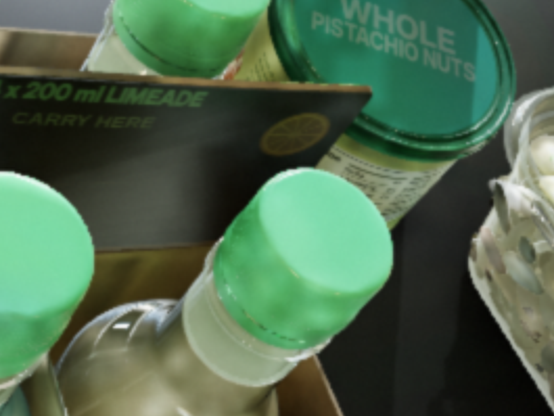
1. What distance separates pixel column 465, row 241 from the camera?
That's 46.1 cm.
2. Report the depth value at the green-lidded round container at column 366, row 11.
Somewhere near 40.0 cm.
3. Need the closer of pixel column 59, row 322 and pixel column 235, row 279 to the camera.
Pixel column 59, row 322, it seems.
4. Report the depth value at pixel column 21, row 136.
20.2 cm.
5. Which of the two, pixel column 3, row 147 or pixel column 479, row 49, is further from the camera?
Pixel column 479, row 49 lies farther out.
